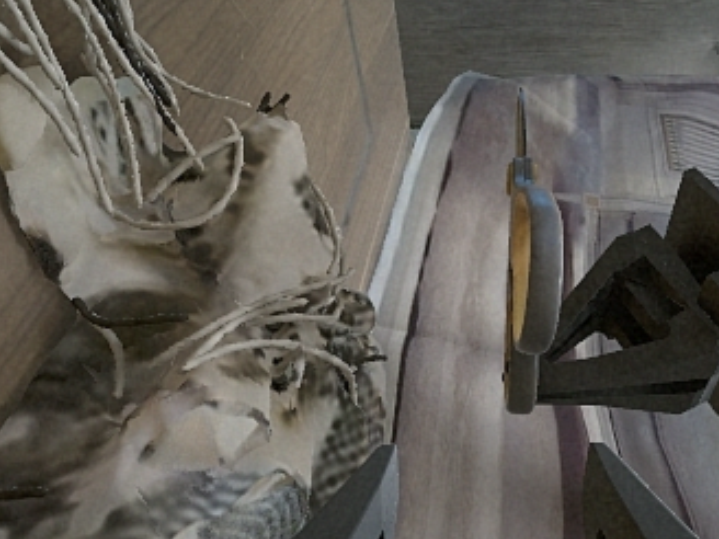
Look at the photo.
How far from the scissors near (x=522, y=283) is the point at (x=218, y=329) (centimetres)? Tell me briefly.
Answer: The 3D distance between the point at (x=218, y=329) and the scissors near (x=522, y=283) comes to 11.5 centimetres.
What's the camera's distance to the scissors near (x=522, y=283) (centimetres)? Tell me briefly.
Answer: The camera is separated from the scissors near (x=522, y=283) by 20.2 centimetres.
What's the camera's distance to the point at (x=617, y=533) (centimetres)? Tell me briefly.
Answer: The point at (x=617, y=533) has a depth from the camera of 8.0 centimetres.
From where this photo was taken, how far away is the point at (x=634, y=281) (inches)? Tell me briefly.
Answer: Looking through the camera, the point at (x=634, y=281) is about 9.0 inches away.
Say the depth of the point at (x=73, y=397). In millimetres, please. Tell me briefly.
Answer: From where the picture was taken, the point at (x=73, y=397) is about 244 millimetres away.
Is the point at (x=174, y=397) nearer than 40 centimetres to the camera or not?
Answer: Yes.
